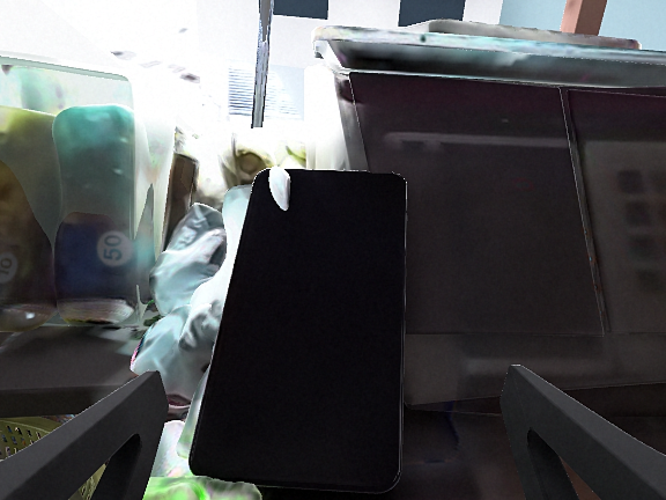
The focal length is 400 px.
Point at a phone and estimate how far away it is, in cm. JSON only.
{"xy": [325, 359], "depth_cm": 16.1}
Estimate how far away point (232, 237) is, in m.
0.339
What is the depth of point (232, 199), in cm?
33.2
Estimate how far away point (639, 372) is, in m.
0.184
